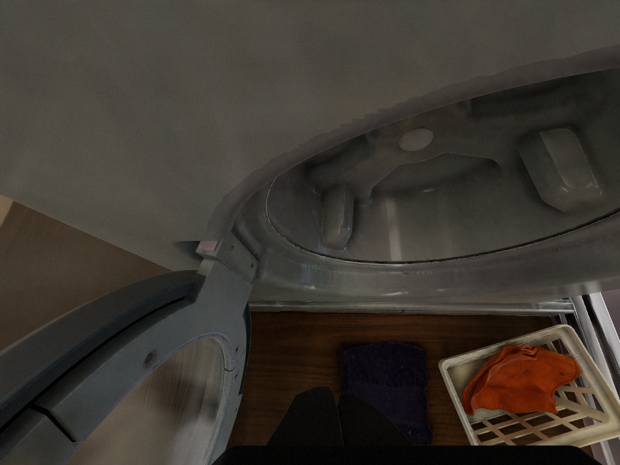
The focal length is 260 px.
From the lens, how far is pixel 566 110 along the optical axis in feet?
0.603

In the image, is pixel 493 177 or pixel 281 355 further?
pixel 281 355

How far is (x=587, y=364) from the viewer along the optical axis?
27.5cm

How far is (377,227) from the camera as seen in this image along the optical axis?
11.91 inches

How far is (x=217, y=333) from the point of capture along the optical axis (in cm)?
16.5

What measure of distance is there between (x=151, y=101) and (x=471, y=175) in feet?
1.000

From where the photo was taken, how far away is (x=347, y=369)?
0.326 meters

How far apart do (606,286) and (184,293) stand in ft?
1.041

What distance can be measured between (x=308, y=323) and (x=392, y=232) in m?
0.171

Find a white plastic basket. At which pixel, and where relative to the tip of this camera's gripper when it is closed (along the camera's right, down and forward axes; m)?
[458,378], offset (0.179, 0.128, 0.247)

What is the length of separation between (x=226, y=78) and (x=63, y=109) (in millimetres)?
39

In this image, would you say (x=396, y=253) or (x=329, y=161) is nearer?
(x=329, y=161)

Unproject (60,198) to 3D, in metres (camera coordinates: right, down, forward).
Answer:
(-0.090, -0.012, 0.094)

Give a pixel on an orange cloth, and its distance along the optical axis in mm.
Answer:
[501,379], 304 mm

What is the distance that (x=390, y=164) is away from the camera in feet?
0.797

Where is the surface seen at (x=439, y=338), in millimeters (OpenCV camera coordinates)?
(171, 139, 345)

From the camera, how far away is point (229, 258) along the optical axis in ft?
0.520

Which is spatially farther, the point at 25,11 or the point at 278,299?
the point at 278,299

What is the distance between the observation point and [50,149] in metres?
0.069
